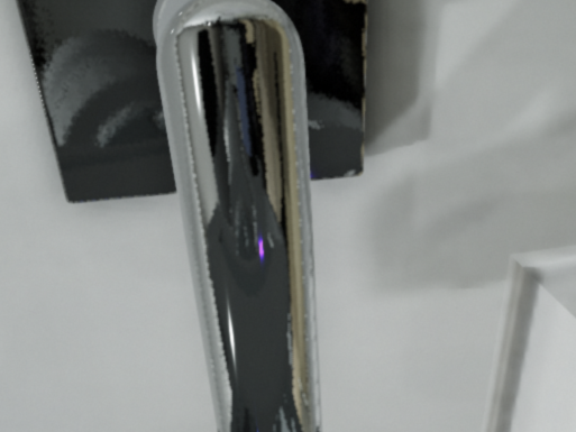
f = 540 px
the spot at [211, 56] distance from viewpoint = 6 cm.
dist the spot at [389, 415] to the spot at [35, 117] = 14 cm.
camera-to-spot at [501, 102] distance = 14 cm.
the spot at [474, 43] range from camera = 13 cm.
true distance the spot at [21, 226] to the spot at [501, 102] = 12 cm.
camera-nearest of the spot at [35, 117] and the spot at [389, 415] = The spot at [35, 117].
